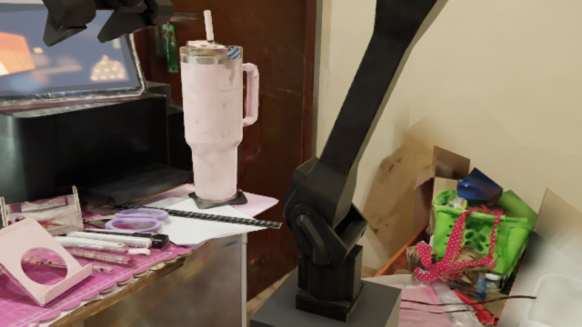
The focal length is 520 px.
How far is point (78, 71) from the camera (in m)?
0.864
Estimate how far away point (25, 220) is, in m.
0.660
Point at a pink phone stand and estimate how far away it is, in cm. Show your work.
Location: (14, 240)
Edges: (3, 228), (69, 287)
Size in pixels = √((69 - 3)² + (287 - 228)²) = 89 px
Real size ≈ 11.0 cm
Distance from the camera = focal length × real size / size in pixels = 520 × 11.0 / 89 = 64.3 cm
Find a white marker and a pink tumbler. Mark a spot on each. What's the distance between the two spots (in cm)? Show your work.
White marker: pixel (71, 234), depth ≈ 74.4 cm
Pink tumbler: pixel (201, 72), depth ≈ 81.5 cm
Difference across the image ≈ 29.9 cm
Depth difference = 81.5 - 74.4 = 7.1 cm
Total distance = √(difference across the image² + depth difference²) = √(29.9² + 7.1²) = 30.7 cm
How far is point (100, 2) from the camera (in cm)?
60.6
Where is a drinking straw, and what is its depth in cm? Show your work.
Location: (206, 14)
Edges: (207, 10), (211, 45)
Size in pixels = √((211 - 207)² + (45 - 10)²) = 35 px
Real size ≈ 5.4 cm
Distance from the camera = focal length × real size / size in pixels = 520 × 5.4 / 35 = 80.2 cm
